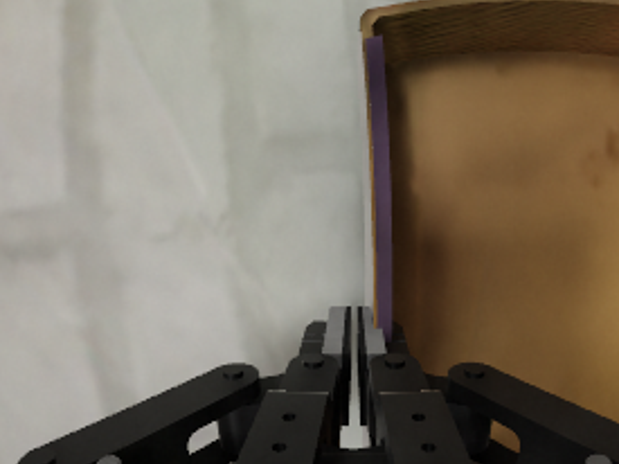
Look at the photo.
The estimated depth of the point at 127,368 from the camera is 16.3 cm.
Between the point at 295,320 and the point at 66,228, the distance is 9.5 cm.
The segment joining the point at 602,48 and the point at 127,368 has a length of 21.8 cm.
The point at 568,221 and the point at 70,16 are 20.5 cm apart.
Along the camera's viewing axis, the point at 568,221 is 17.5 cm out.
